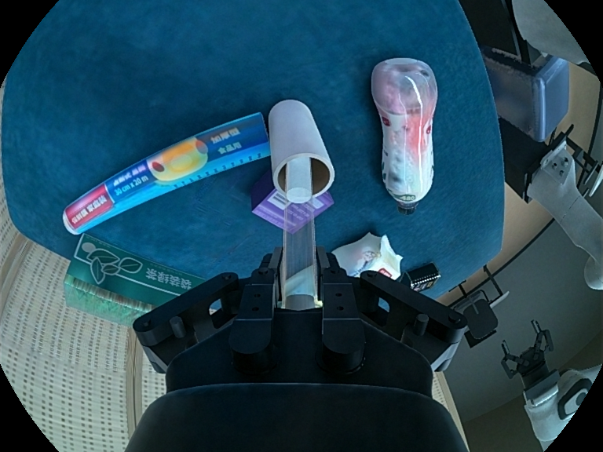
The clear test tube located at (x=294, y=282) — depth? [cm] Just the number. 12.3
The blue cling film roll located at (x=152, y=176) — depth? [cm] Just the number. 18.8
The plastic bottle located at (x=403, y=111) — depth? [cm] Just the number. 17.8
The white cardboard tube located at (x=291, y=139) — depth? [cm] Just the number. 15.8
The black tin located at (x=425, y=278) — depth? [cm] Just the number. 52.7
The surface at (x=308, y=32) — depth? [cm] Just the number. 16.0
